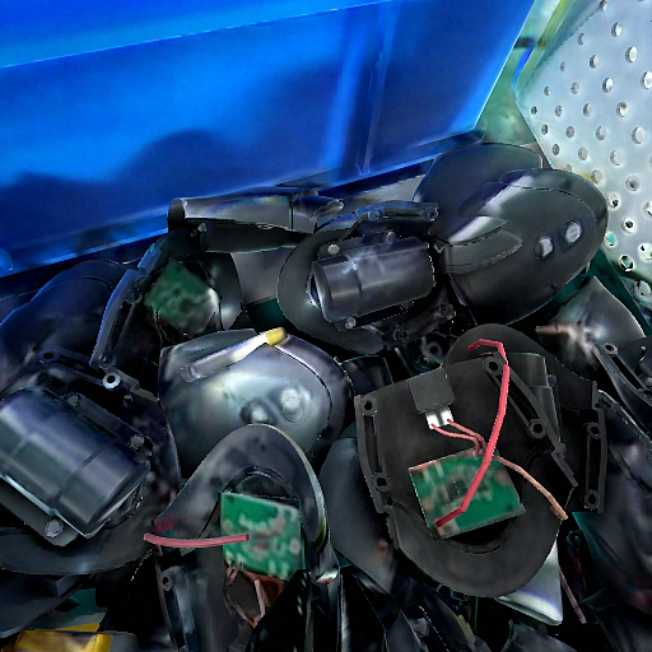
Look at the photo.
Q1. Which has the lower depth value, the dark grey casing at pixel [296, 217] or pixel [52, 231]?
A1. The dark grey casing at pixel [296, 217]

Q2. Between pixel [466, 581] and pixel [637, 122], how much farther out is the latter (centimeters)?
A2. Around 4.1 centimeters

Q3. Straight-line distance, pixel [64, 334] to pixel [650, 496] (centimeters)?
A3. Around 18.7 centimeters

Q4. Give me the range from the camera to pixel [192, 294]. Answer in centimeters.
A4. Around 15.4 centimeters

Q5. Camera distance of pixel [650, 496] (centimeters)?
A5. Around 12.0 centimeters

